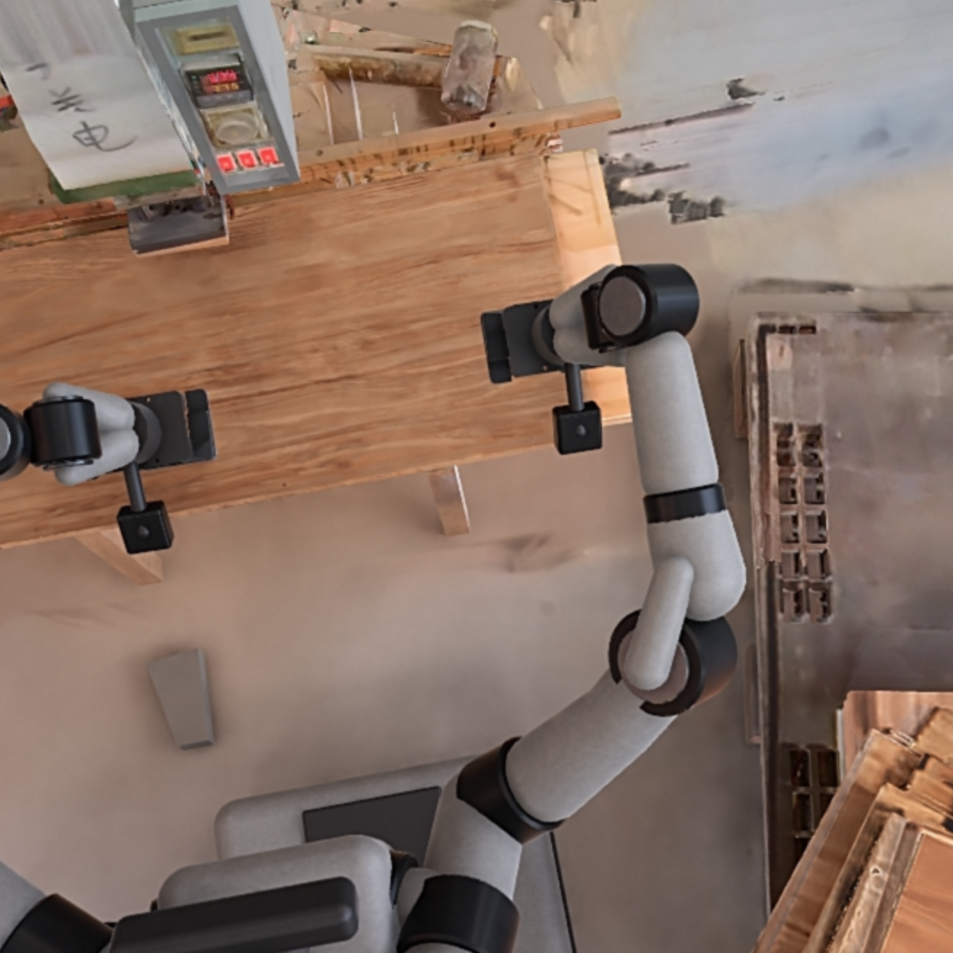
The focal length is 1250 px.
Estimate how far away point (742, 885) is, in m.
1.87
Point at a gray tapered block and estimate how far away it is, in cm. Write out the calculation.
Pixel: (191, 723)
Endpoints: (174, 655), (202, 747)
Apparent size = sqrt((202 - 174)**2 + (747 - 655)**2) = 96 px
True size ~ 15.3 cm
Distance from the camera = focal length * true size / apparent size = 1250 * 15.3 / 96 = 199.2 cm
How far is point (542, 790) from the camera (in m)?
1.07
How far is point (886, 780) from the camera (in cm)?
150.3
